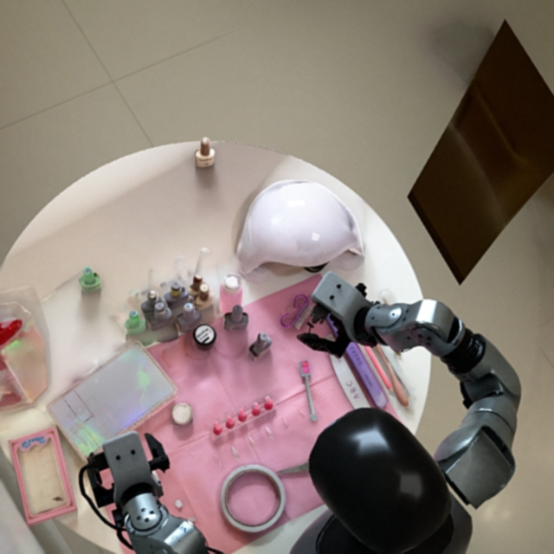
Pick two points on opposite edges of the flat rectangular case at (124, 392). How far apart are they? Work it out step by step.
Real span ≈ 17.1 cm
Opposite edges: (64, 436), (160, 367)
Apparent span = √((160 - 64)² + (436 - 367)²) = 118 px
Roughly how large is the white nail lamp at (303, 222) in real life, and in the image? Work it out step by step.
Real span ≈ 18.3 cm
Opposite edges: (243, 229), (354, 217)
Apparent span = √((354 - 243)² + (229 - 217)²) = 112 px
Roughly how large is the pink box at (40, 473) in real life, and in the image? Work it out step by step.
Real span ≈ 12.6 cm
Opposite edges: (30, 433), (52, 518)
Apparent span = √((52 - 30)² + (518 - 433)²) = 88 px
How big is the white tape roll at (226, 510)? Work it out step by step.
Real span ≈ 9.7 cm
Opposite edges: (253, 465), (253, 532)
Apparent span = 532 - 465 = 67 px
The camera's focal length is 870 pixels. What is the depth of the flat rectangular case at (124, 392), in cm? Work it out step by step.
Depth = focal length × real span / apparent span = 870 × 17.1 / 118 = 126.1 cm
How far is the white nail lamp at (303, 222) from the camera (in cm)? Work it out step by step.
Depth = focal length × real span / apparent span = 870 × 18.3 / 112 = 142.2 cm
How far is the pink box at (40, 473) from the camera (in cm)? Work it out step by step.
Depth = focal length × real span / apparent span = 870 × 12.6 / 88 = 124.6 cm
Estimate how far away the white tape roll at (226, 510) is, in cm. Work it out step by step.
Depth = focal length × real span / apparent span = 870 × 9.7 / 67 = 126.0 cm
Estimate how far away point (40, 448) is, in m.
1.262
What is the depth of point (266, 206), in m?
1.387
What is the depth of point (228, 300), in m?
1.330
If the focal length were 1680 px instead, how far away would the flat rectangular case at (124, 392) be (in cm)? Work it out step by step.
Depth = focal length × real span / apparent span = 1680 × 17.1 / 118 = 243.5 cm
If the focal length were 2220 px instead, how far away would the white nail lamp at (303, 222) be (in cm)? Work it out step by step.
Depth = focal length × real span / apparent span = 2220 × 18.3 / 112 = 362.7 cm
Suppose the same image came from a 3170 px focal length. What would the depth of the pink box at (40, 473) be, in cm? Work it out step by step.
Depth = focal length × real span / apparent span = 3170 × 12.6 / 88 = 453.9 cm
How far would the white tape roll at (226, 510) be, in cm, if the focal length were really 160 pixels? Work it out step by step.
Depth = focal length × real span / apparent span = 160 × 9.7 / 67 = 23.2 cm
